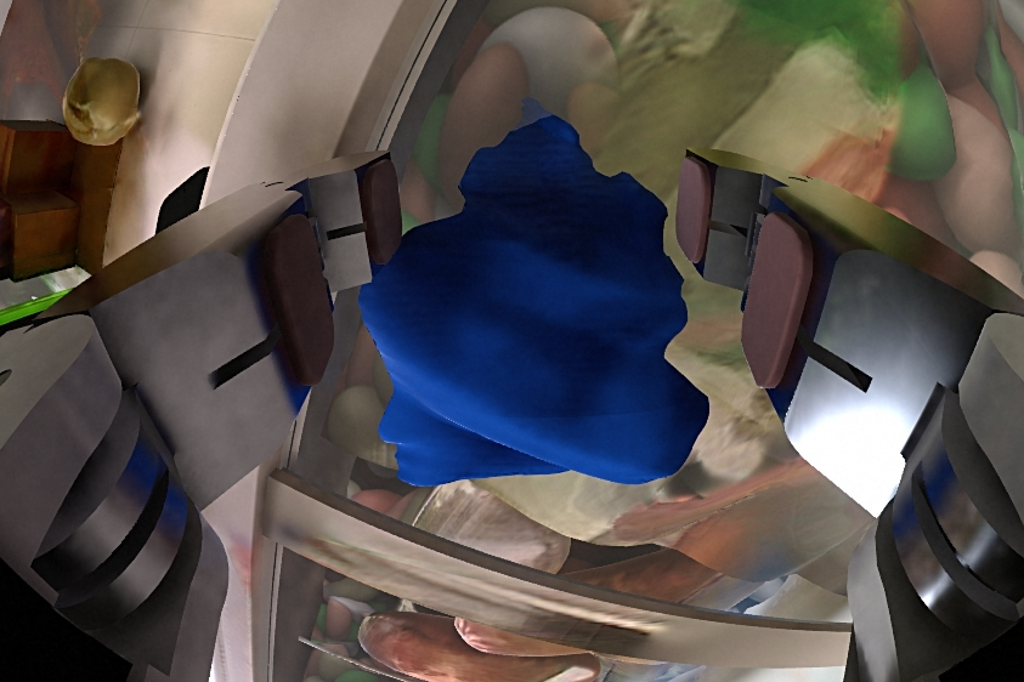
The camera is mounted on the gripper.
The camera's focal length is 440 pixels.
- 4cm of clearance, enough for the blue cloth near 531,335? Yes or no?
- No
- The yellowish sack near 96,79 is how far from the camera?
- Approx. 70.4cm
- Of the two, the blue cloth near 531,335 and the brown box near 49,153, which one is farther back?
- The brown box
